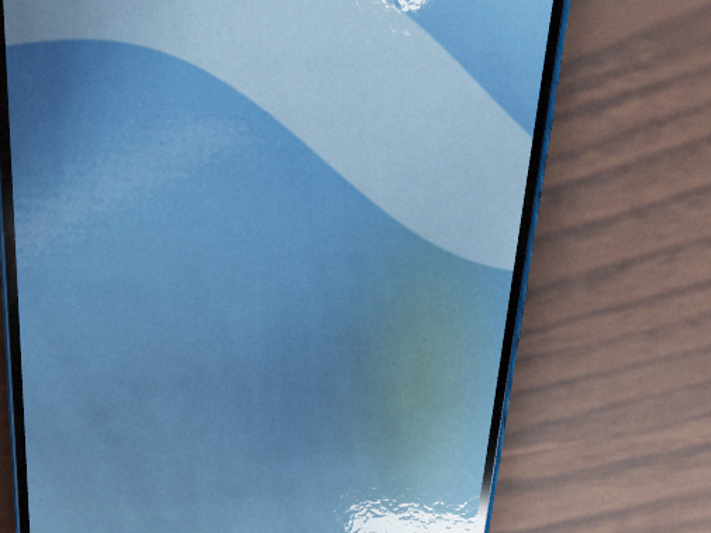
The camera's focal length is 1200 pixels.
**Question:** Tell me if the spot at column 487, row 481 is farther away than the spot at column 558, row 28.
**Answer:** Yes

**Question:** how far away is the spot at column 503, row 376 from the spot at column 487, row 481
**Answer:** Around 19mm

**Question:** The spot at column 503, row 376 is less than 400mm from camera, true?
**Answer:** Yes

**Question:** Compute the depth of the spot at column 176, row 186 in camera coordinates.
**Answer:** Around 166mm

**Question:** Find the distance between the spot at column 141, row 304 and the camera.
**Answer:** Around 173mm

